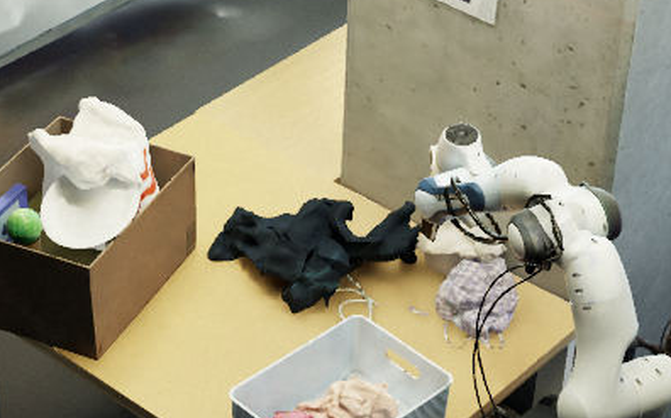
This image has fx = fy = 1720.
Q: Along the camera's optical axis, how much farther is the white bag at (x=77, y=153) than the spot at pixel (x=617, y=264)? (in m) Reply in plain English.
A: The range offset of the white bag at (x=77, y=153) beyond the spot at pixel (x=617, y=264) is 0.63 metres.
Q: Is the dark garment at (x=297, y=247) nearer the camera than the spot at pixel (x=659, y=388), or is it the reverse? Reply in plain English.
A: Between the dark garment at (x=297, y=247) and the spot at pixel (x=659, y=388), the lens is nearest to the spot at pixel (x=659, y=388).
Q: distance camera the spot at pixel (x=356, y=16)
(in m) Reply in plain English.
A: The image puts the spot at pixel (x=356, y=16) at a depth of 4.04 metres.
